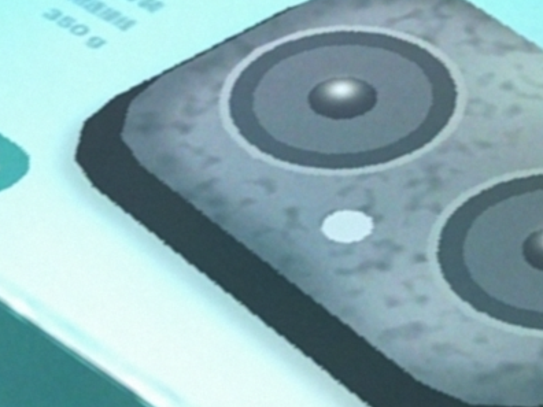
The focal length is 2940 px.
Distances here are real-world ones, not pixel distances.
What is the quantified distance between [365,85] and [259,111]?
0.054ft

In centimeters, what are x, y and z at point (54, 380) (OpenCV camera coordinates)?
(-3.0, 2.4, 40.2)

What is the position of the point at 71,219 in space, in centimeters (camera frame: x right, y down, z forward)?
(-2.8, 0.2, 41.4)

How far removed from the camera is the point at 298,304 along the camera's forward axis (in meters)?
0.397

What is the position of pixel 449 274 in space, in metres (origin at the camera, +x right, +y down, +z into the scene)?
(0.024, 0.010, 0.400)

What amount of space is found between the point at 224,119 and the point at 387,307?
48 mm

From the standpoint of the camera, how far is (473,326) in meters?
0.392

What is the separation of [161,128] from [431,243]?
0.048 meters

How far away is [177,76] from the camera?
0.438 m

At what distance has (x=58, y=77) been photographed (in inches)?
17.31

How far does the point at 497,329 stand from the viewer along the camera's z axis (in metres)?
0.391

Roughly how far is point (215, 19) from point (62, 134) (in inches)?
1.37

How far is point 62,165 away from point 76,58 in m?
0.026

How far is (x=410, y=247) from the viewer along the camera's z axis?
1.328 feet

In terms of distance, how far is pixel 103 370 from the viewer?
0.390 m

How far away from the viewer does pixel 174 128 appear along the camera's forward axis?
0.429m

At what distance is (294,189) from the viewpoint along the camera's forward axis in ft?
1.365
